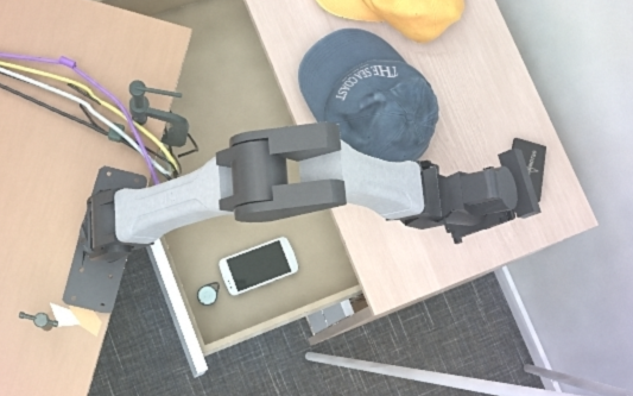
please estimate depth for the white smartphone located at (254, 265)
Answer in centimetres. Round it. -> That's 162 cm.
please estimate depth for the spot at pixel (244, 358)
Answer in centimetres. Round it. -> That's 208 cm.
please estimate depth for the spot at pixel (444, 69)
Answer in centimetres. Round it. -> That's 157 cm.
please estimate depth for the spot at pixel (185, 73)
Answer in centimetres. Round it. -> That's 169 cm.
